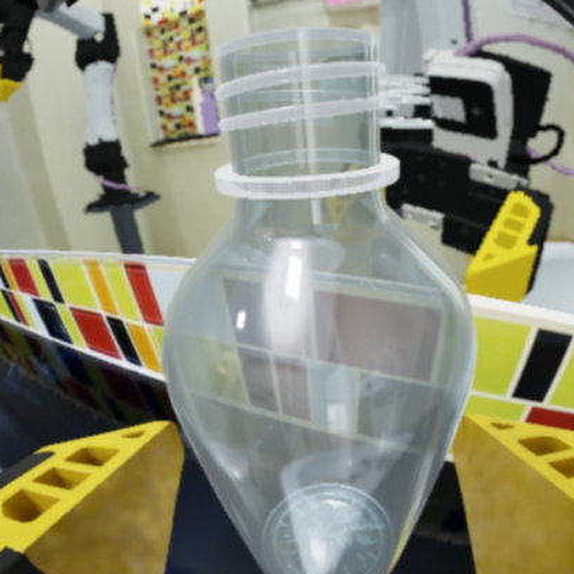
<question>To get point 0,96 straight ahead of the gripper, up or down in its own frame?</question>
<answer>It's up.</answer>
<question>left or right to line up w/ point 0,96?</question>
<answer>It's left for point 0,96.</answer>
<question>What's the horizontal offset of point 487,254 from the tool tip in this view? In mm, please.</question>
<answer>It's 55mm to the right.</answer>
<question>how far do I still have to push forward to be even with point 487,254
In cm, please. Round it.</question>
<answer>Approx. 3cm.</answer>
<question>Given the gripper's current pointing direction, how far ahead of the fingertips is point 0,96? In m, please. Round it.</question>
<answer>Point 0,96 is 0.12m ahead.</answer>
